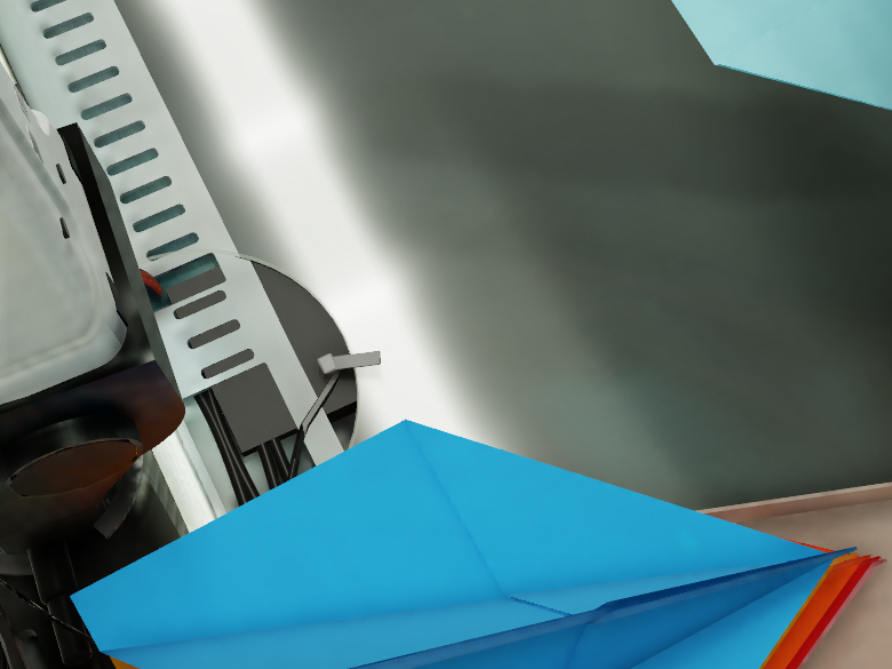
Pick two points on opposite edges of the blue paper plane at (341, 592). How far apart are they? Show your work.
Real span ≈ 20.1 cm
Opposite edges: (75, 592), (810, 592)
Span in pixels = 810 - 75 = 735 px
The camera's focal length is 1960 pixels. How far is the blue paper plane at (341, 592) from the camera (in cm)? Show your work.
Depth = focal length × real span / span in pixels = 1960 × 20.1 / 735 = 53.6 cm
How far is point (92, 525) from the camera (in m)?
0.588
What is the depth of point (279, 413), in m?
0.622
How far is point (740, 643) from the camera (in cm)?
54.3
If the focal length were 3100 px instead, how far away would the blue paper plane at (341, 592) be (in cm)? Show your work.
Depth = focal length × real span / span in pixels = 3100 × 20.1 / 735 = 84.8 cm
